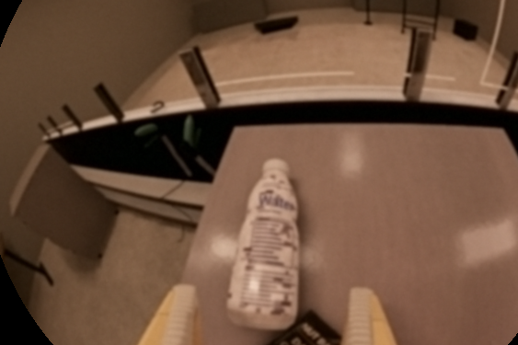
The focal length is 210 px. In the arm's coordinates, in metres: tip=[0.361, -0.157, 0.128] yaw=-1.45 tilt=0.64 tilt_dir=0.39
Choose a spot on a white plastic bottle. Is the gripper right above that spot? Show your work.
White plastic bottle: at (277, 270)
Going straight down, the gripper lands at: (280, 295)
Error right in the picture: about -0.002 m
Error up in the picture: about 0.023 m
Picture right, in the arm's axes = (cos(yaw), sin(yaw)) = (cos(-1.45), sin(-1.45)) = (0.121, -0.993)
Picture up, in the arm's axes = (-sin(yaw), cos(yaw)) = (0.993, 0.121)
Move = error right * picture right + error up * picture up = -0.002 * (0.121, -0.993) + 0.023 * (0.993, 0.121) = (0.023, 0.005) m
New position = tip + move = (0.361, -0.157) + (0.023, 0.005) = (0.384, -0.152) m
Length of the move = sqrt(0.023^2 + 0.005^2) = 0.024 m
Lined up (within 0.02 m)? 0.024 >= 0.02, so no
